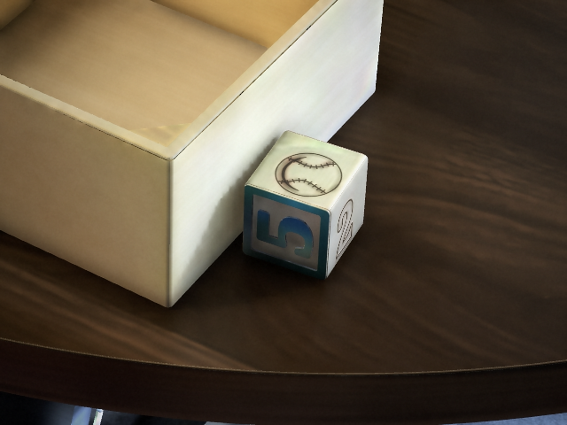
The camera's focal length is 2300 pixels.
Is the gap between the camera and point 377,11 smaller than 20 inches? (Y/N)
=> N
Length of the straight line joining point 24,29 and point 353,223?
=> 6.1 inches
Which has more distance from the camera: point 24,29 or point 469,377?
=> point 24,29
